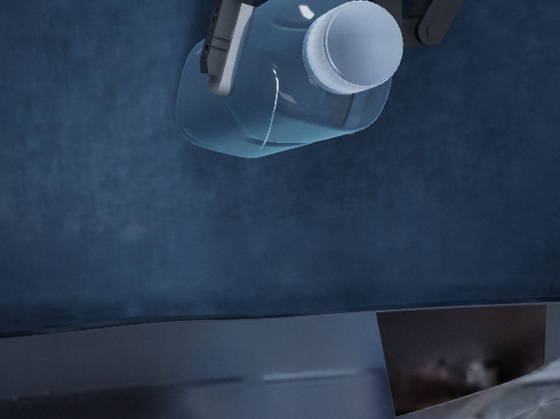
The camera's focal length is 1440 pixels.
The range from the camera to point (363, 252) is 28.6 inches.
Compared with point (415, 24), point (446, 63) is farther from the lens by 5.4 inches.
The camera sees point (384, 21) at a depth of 20.7 inches.
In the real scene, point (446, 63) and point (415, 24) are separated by 5.6 inches, point to point.
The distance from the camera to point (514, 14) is 30.0 inches.
